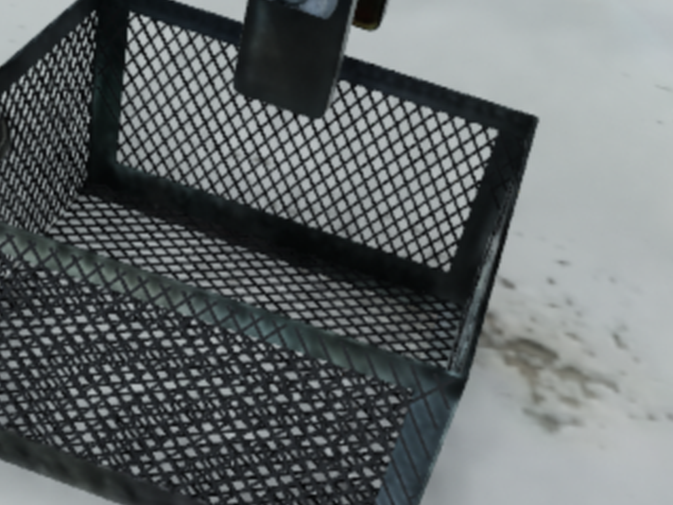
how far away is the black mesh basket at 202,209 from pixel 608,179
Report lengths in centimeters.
13.8 centimetres.

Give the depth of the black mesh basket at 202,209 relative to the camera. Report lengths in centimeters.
31.0 centimetres.

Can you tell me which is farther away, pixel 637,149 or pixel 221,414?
Pixel 637,149.

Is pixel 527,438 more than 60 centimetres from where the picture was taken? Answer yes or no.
No.

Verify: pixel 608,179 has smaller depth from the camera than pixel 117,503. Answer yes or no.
No.

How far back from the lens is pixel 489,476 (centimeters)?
26.0 centimetres.

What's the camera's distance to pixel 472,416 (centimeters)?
27.5 centimetres.

